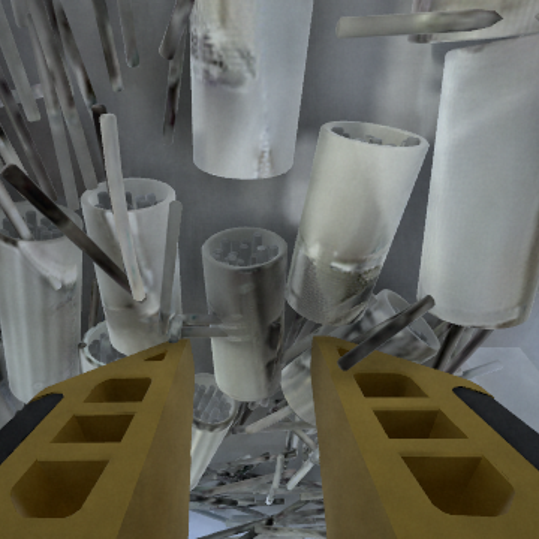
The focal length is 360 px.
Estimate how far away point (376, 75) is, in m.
0.075
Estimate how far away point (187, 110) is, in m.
0.081
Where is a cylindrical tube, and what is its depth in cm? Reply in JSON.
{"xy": [261, 268], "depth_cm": 7.9}
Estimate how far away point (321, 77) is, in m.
0.076
